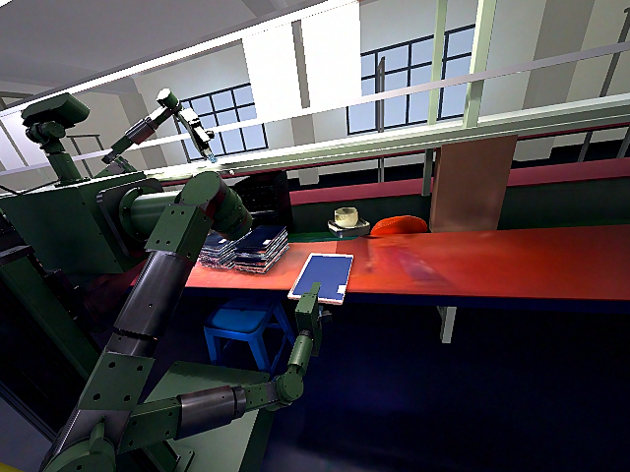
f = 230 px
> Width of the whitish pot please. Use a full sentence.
From the image, the width of the whitish pot is estimated at 18.3 cm.
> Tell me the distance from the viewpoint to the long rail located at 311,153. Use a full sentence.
The photo places the long rail located at 311,153 at a depth of 103.4 cm.
